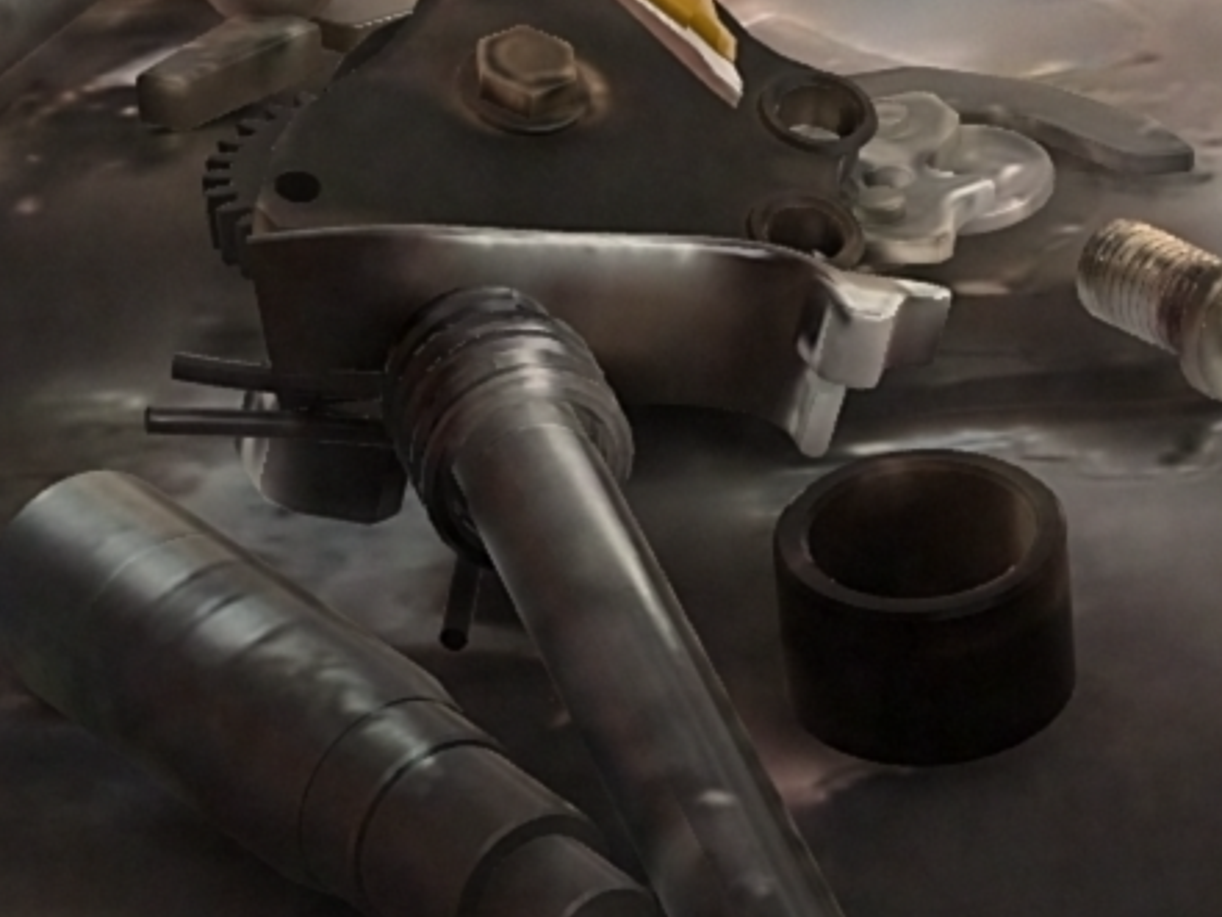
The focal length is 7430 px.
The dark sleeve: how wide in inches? 1.2 inches.
